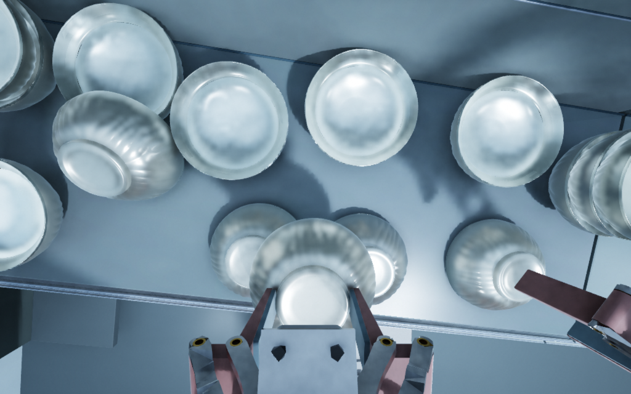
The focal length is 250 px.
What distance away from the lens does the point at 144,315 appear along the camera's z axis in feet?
4.518

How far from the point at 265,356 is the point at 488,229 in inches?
12.64

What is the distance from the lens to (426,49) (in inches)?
9.52

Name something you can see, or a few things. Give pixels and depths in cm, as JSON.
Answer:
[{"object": "steel bowl", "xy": [207, 123], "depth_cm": 27.3}]

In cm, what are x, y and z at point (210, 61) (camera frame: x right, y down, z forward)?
(-12.3, -15.9, 29.2)

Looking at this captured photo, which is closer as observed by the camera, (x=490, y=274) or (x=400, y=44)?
(x=400, y=44)

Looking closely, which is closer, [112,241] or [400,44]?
[400,44]

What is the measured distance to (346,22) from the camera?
0.219m

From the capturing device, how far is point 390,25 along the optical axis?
21.5cm

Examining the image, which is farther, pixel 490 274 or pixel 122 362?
pixel 122 362

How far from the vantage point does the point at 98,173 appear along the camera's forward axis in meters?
0.229

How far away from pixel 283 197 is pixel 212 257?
0.350ft

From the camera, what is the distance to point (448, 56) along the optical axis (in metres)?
0.249

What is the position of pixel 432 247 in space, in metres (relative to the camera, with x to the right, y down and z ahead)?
(0.152, 0.065, 0.323)

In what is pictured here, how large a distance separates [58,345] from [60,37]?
1.892 meters

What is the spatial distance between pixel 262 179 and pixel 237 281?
120 mm

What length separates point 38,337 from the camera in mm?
1260

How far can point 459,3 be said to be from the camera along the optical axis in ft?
0.598
